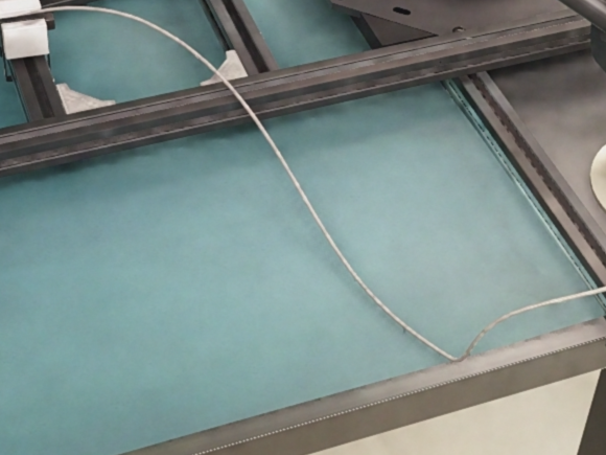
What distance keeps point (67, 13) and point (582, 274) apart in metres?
0.39

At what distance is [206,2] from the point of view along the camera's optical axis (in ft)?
2.92

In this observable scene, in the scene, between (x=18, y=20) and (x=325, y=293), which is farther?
(x=18, y=20)

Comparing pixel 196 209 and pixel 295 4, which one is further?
pixel 295 4

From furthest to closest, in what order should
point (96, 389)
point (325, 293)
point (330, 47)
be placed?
point (330, 47) > point (325, 293) > point (96, 389)

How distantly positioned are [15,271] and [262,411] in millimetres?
164

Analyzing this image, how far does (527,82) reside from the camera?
2.892ft

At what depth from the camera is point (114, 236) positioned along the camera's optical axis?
0.77 m

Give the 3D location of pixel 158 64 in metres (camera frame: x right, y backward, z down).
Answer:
(-0.092, -0.882, -0.104)

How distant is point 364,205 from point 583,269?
5.07 inches

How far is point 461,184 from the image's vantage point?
81.0cm

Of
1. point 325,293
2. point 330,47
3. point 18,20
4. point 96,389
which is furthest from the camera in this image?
point 330,47

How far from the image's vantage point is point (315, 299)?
0.74 metres

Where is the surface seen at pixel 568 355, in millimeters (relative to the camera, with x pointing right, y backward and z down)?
(140, -730, 67)

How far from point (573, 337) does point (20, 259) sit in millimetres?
301

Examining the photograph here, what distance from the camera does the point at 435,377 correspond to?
2.330 feet

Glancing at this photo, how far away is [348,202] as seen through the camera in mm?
798

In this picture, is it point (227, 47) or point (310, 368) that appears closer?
point (310, 368)

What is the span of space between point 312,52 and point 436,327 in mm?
240

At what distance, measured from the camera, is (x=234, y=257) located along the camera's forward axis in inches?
30.08

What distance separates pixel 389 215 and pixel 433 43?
12.0 centimetres

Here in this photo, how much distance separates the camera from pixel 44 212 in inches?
30.89

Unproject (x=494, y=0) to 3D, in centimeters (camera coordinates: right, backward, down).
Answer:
(12.2, -88.7, -14.5)
